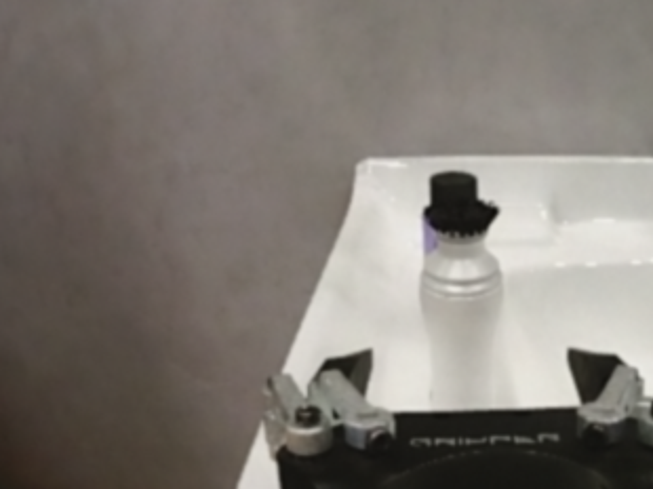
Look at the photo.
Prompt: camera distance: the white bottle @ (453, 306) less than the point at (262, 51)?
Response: yes

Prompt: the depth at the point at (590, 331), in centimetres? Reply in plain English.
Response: The photo places the point at (590, 331) at a depth of 52.6 cm.

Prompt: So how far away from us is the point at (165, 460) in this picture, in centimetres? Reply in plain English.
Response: The distance from the camera to the point at (165, 460) comes out to 94.6 cm.

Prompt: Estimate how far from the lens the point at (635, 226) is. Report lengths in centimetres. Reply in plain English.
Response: The range from the camera to the point at (635, 226) is 56.5 cm.

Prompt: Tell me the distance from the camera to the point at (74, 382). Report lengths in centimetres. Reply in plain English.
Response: In camera coordinates, the point at (74, 382) has a depth of 91.0 cm.

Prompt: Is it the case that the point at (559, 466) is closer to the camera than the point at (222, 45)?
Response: yes

